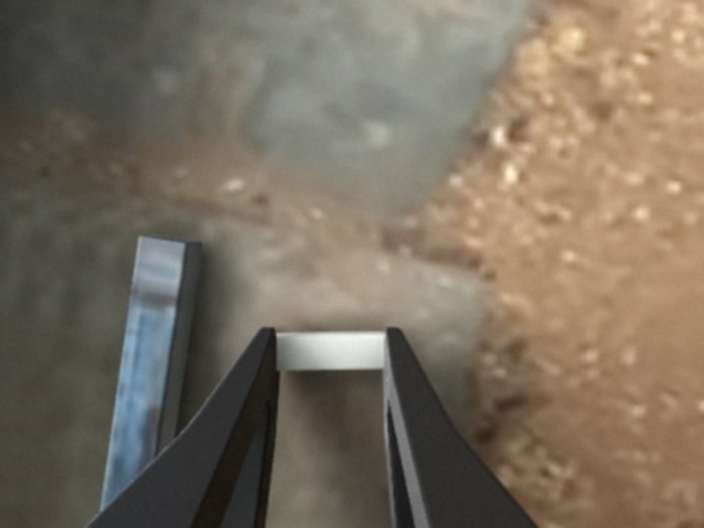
distance camera the spot at pixel x=404, y=362
[A] 194 mm
[B] 132 mm
[C] 89 mm
[D] 287 mm
C
Estimate the distance between the camera and the spot at pixel x=442, y=439.
[A] 70 mm
[B] 245 mm
[C] 131 mm
[D] 37 mm
A
What's the distance from my viewpoint to the spot at pixel x=147, y=480?
[A] 62 mm
[B] 29 mm
A
From this vantage point, how far off is the spot at pixel x=407, y=399?
[A] 79 mm
[B] 148 mm
[C] 42 mm
[D] 277 mm
A
How far back is the spot at pixel x=356, y=333 relative to the spot at pixel x=444, y=458, as seen by the camera?
[A] 194 mm
[B] 43 mm
[C] 91 mm
[D] 20 mm
B
How long would a straight line from the spot at pixel x=356, y=333 to the spot at pixel x=404, y=362 be?
[A] 44 mm
[B] 186 mm
[C] 22 mm
[D] 91 mm
C
How far back from the lens is the spot at pixel x=150, y=451?
[A] 54 mm
[B] 106 mm
B
